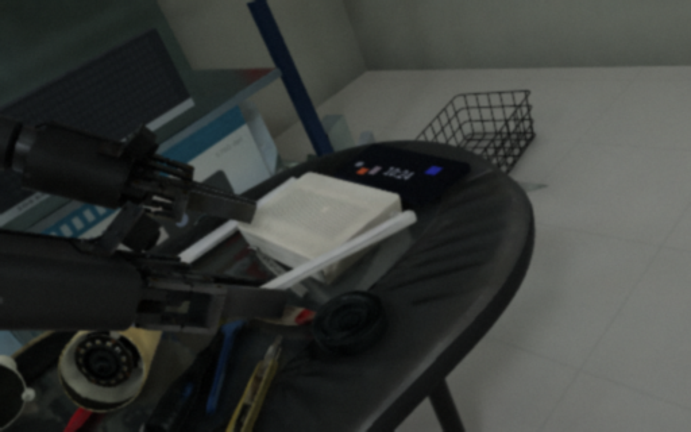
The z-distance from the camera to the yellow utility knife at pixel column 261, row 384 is 45.5 cm.
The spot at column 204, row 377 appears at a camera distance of 50.2 cm.
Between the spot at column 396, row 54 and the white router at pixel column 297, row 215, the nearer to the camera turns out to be the white router at pixel column 297, row 215.
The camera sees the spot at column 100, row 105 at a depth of 120.7 cm.
